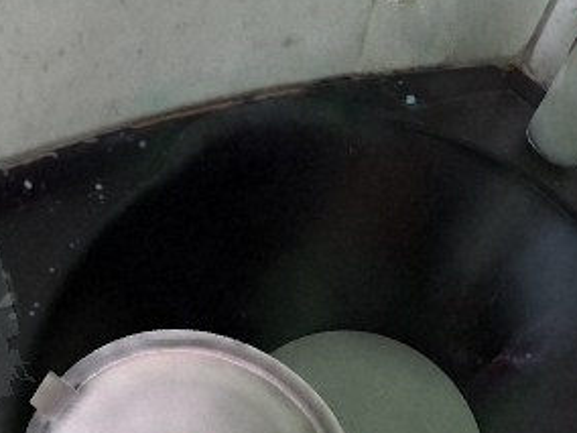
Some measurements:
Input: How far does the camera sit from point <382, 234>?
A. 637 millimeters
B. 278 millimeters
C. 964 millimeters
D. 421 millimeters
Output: D
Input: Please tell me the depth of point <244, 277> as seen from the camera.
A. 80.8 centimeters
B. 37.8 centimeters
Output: B
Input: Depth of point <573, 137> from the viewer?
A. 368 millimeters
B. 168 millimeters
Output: A
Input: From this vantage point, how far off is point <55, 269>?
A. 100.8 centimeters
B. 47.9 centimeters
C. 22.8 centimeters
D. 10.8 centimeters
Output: C
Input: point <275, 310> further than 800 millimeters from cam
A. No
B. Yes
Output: A
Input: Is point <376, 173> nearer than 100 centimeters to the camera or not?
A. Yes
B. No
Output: A
